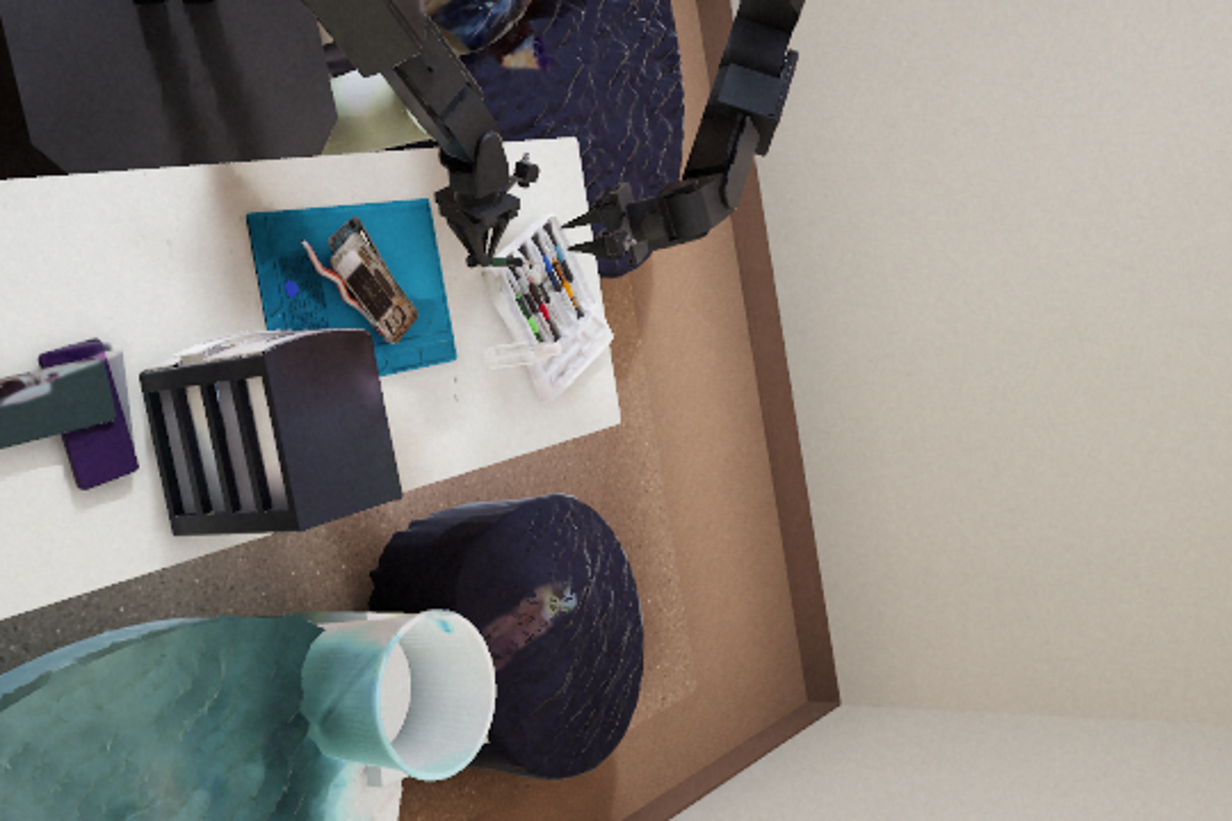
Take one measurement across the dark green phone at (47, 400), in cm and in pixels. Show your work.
Actual span ≈ 7.2 cm
Edges: (39, 369), (56, 435)
Span in pixels = √((56 − 39)² + (435 − 369)²) = 68 px
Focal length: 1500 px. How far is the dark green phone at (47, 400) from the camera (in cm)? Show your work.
Depth = focal length × actual span ÷ span in pixels = 1500 × 7.2 ÷ 68 = 158.8 cm
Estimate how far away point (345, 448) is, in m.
1.655
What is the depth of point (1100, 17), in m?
3.377
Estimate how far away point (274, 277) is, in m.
1.881
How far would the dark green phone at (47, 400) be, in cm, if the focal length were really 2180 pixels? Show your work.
Depth = focal length × actual span ÷ span in pixels = 2180 × 7.2 ÷ 68 = 230.8 cm
